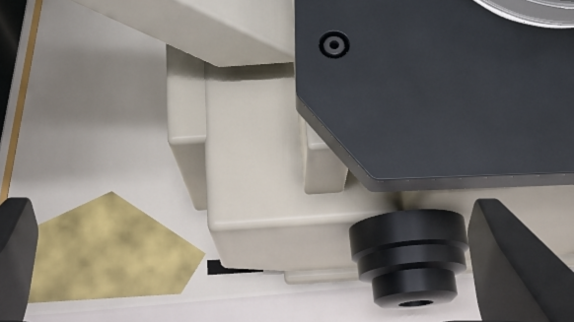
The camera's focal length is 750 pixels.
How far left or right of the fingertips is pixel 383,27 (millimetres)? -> right by 44 millimeters
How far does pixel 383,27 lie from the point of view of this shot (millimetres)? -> 255 millimeters
